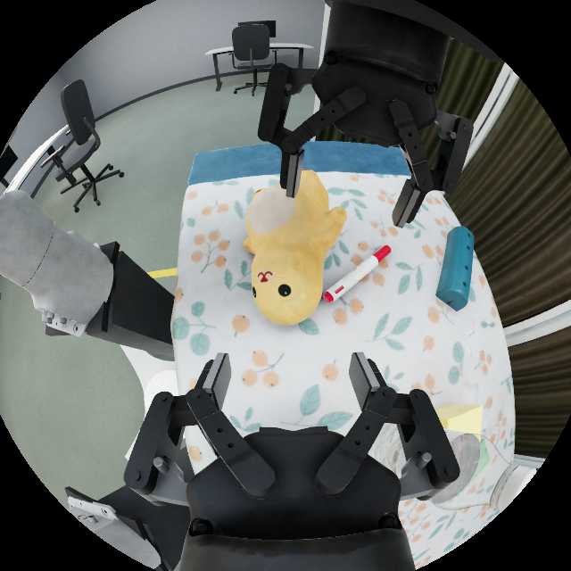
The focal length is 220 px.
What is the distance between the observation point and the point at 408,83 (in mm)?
72

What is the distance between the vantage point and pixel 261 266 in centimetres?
21.9

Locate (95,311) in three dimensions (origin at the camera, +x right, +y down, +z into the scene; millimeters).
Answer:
(-313, 43, 258)

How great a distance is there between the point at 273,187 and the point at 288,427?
0.985ft

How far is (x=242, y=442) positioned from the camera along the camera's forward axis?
6.8cm

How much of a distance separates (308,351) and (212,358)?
0.124 m

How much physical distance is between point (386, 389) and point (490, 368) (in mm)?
367

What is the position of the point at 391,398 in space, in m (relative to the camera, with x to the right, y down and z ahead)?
(0.055, 0.059, 0.092)

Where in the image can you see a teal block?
(456, 293)

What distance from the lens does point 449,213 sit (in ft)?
1.238

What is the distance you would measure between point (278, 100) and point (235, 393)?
0.971 feet

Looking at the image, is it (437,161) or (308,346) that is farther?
(308,346)

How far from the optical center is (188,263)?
310 mm

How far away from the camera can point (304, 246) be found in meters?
0.225

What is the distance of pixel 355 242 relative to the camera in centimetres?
33.2

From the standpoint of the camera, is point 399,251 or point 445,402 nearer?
point 445,402

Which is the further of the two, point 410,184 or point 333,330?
point 333,330

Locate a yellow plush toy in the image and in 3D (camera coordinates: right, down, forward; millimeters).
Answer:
(288, 243), at (3, -44, 223)

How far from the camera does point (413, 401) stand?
0.288 feet
